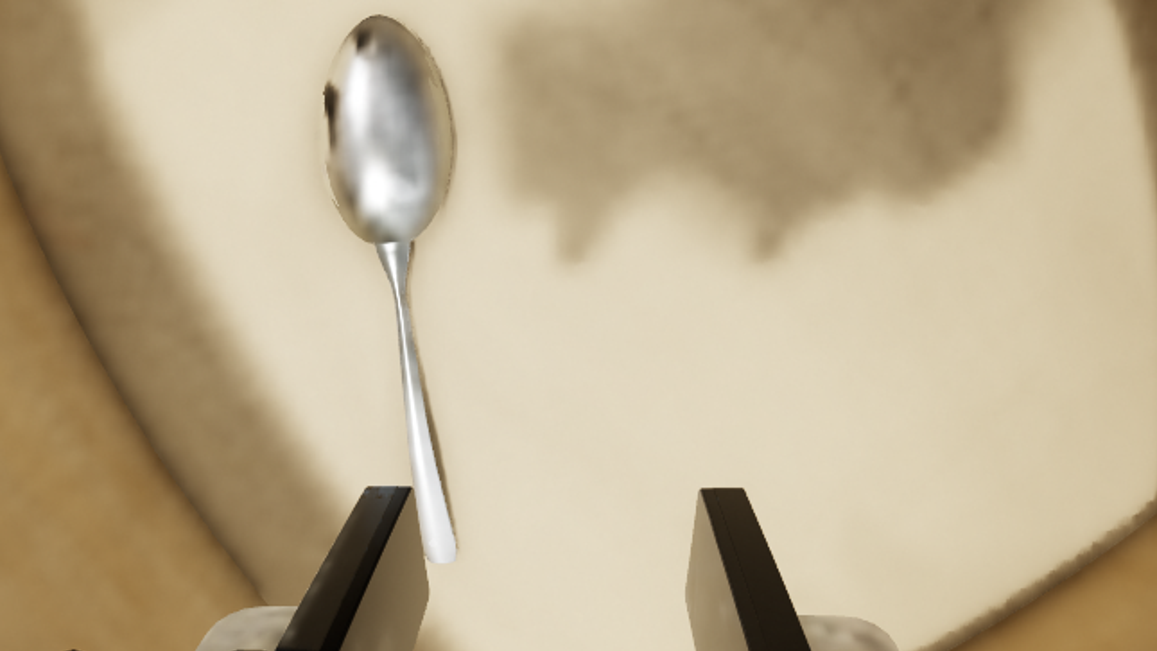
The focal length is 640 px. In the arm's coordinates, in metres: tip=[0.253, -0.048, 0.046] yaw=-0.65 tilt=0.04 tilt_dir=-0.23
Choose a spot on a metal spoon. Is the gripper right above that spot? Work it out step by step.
Metal spoon: pixel (359, 106)
Spot straight below the gripper: (547, 368)
Gap right in the image: about -0.045 m
Gap up in the image: about 0.071 m
Image right, in the arm's axes = (cos(yaw), sin(yaw)) = (cos(-0.65), sin(-0.65)) = (0.796, -0.605)
Image up, in the arm's axes = (-sin(yaw), cos(yaw)) = (0.605, 0.796)
Move = gap right * image right + gap up * image up = -0.045 * (0.796, -0.605) + 0.071 * (0.605, 0.796) = (0.007, 0.084) m
Target = tip + move = (0.253, -0.048) + (0.007, 0.084) = (0.260, 0.036) m
Distance to move = sqrt(0.007^2 + 0.084^2) = 0.084 m
Lined up (within 0.02 m)? 0.084 >= 0.02, so no
